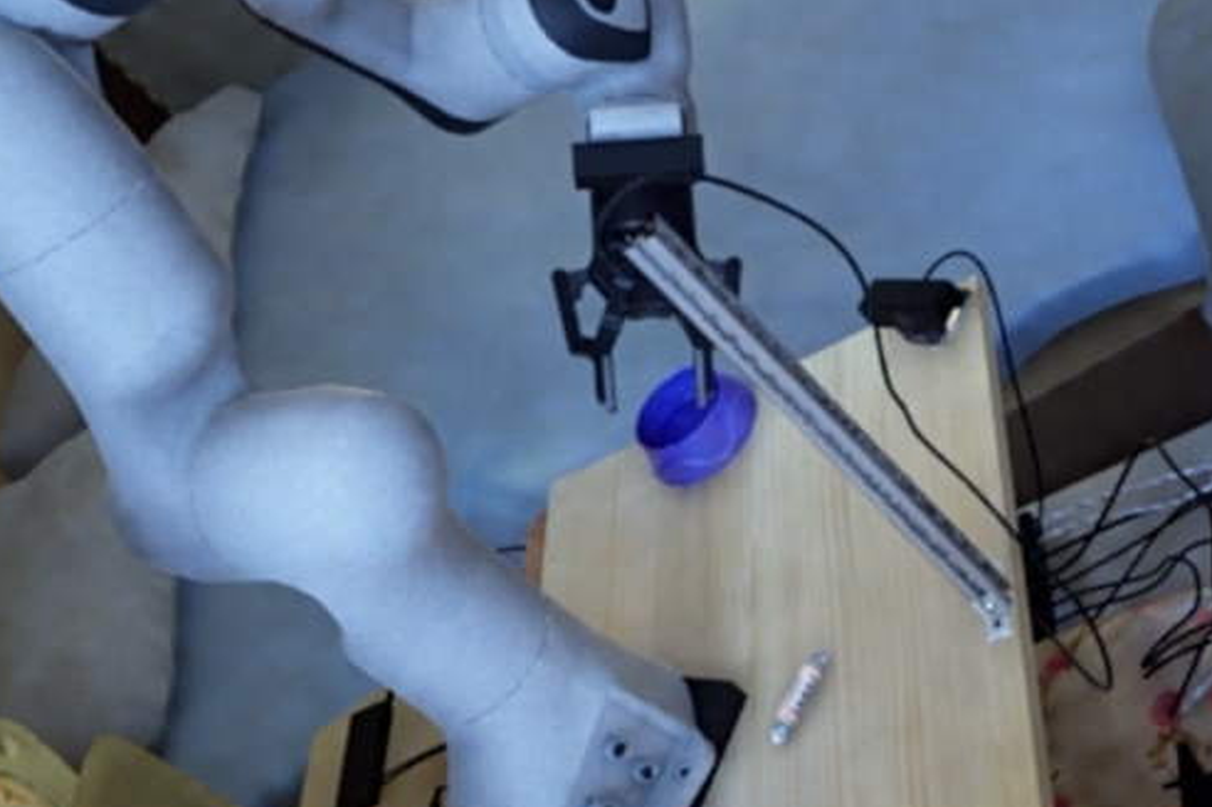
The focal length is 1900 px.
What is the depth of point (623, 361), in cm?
209.5
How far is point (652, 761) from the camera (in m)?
1.253
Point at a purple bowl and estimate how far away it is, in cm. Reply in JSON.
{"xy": [675, 430], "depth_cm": 151.6}
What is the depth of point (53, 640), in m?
2.285
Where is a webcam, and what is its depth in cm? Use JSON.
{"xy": [941, 312], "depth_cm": 134.2}
